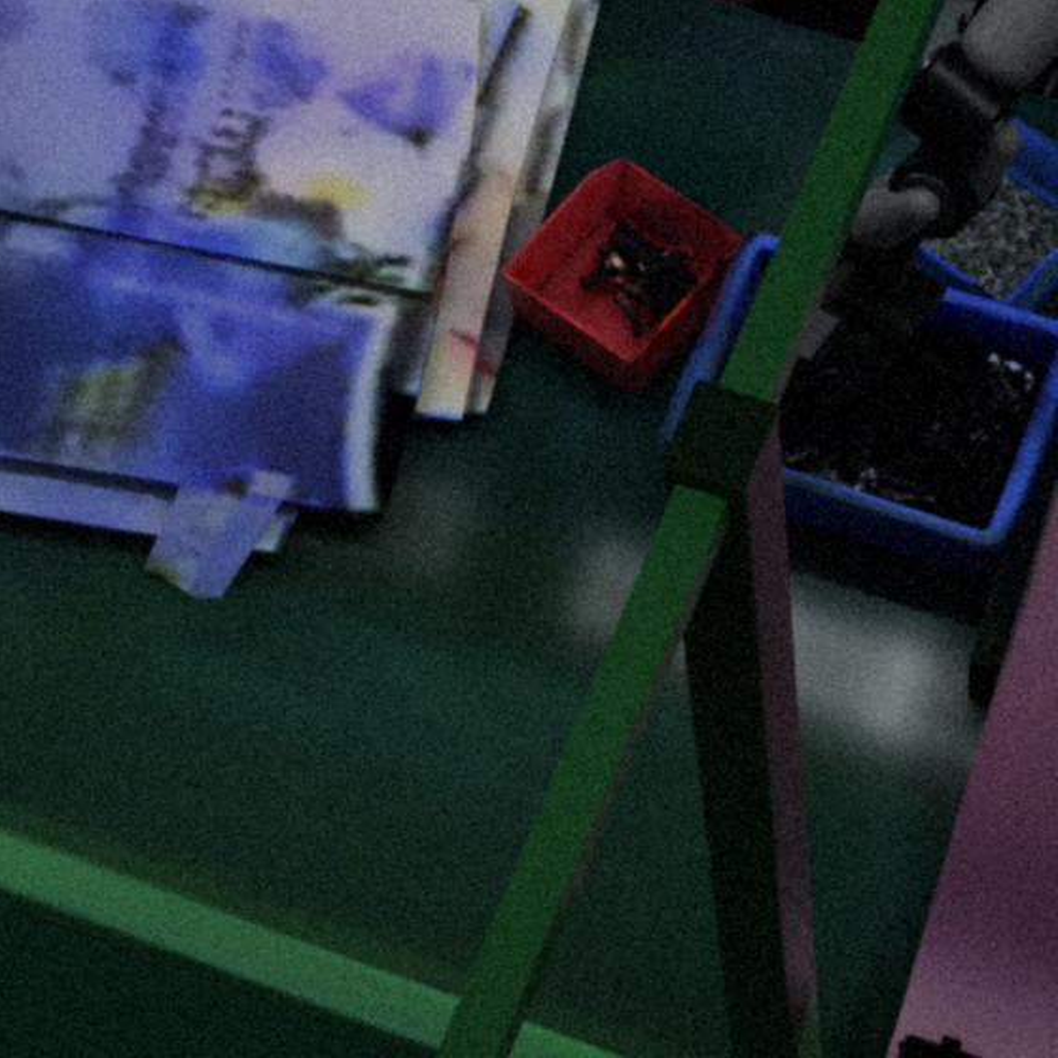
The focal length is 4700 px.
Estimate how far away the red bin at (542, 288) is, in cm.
328.8
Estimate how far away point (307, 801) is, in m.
3.127
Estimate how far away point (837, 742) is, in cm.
310.3
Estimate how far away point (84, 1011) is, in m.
3.074
